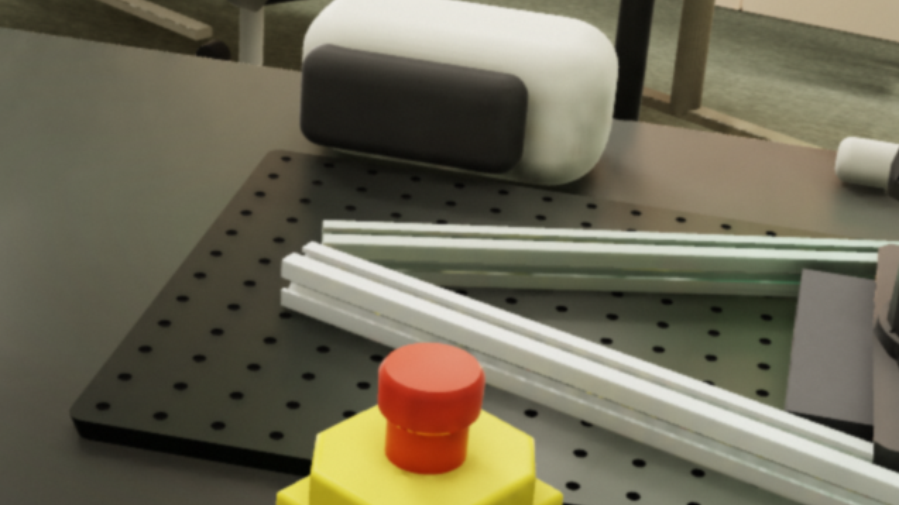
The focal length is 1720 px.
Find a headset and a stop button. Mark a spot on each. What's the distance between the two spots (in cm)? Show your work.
Headset: at (529, 119), depth ≈ 96.3 cm
Stop button: at (422, 476), depth ≈ 61.0 cm
Difference across the image ≈ 14.8 cm
Depth difference = 96.3 - 61.0 = 35.3 cm
Distance = sqrt(difference across the image^2 + depth difference^2) = sqrt(14.8^2 + 35.3^2) = 38.3 cm
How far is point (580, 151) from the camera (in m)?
0.98
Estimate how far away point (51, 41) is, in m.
1.13
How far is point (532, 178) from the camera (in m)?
0.98
